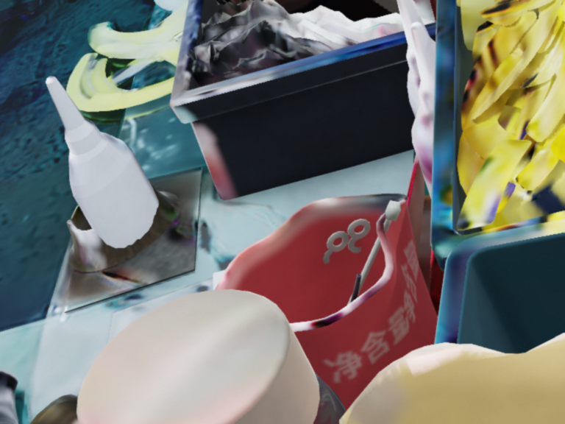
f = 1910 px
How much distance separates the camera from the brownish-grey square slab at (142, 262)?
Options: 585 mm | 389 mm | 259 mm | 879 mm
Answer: 879 mm
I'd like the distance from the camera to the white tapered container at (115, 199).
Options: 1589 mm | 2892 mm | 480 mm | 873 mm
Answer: 873 mm
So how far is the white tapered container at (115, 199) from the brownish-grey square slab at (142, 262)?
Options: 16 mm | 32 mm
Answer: 32 mm
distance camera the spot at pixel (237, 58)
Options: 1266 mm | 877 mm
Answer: 877 mm
